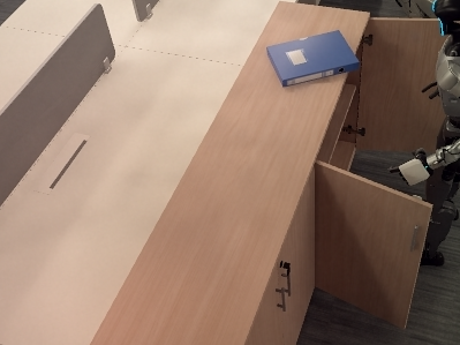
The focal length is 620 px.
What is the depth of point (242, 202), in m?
2.046
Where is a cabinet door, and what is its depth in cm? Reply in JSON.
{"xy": [390, 238], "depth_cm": 222.9}
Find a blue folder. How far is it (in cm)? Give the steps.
Location: (294, 67)
Edge pixels: (273, 67), (351, 48)
Apparent size = √((351 - 273)² + (67 - 48)²) = 80 px
Actual size ≈ 32.8 cm
Distance = focal length · actual size / apparent size = 620 · 32.8 / 80 = 254.2 cm
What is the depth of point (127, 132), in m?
2.520
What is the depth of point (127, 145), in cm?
246.6
